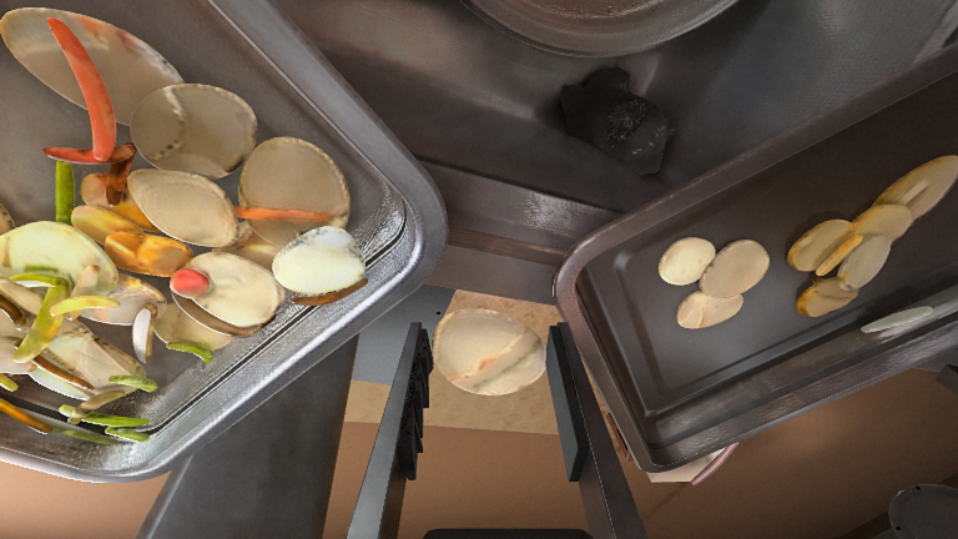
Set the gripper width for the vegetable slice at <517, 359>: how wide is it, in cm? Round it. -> 4 cm, roughly.
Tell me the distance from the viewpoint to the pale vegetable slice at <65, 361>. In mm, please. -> I'd estimate 186 mm.
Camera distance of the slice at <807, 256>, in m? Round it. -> 0.24 m or so.
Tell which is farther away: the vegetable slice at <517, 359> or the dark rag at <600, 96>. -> The more distant is the dark rag.
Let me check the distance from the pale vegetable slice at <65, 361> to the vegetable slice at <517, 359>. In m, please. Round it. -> The distance is about 0.23 m.
